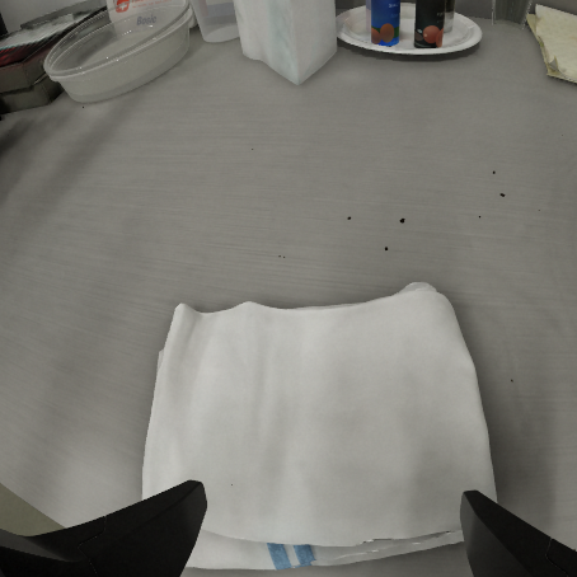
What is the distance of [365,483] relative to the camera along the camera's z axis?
0.178m

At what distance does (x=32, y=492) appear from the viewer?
0.723ft

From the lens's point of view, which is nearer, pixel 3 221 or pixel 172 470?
pixel 172 470

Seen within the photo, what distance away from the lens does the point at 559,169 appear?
11.38 inches

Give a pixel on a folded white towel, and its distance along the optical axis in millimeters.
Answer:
[290,445], 201 millimeters

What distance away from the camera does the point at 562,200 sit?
0.271 meters

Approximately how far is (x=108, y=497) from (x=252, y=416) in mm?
118

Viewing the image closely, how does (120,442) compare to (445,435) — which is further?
(120,442)

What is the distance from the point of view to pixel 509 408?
0.201m

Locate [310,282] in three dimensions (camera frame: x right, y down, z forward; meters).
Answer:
(0.016, -0.004, 0.274)

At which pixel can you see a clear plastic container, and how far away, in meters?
(76, 64), 0.555 meters

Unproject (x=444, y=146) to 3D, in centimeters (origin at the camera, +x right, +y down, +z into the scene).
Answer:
(14.3, -13.2, 32.7)

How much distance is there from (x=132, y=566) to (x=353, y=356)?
164mm

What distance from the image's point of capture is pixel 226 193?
0.337 metres

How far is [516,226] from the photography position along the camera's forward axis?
266 millimetres

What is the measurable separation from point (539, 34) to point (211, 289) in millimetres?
619

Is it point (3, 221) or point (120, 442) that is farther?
point (3, 221)

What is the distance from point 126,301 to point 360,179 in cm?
21.7

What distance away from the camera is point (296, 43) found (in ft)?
1.248
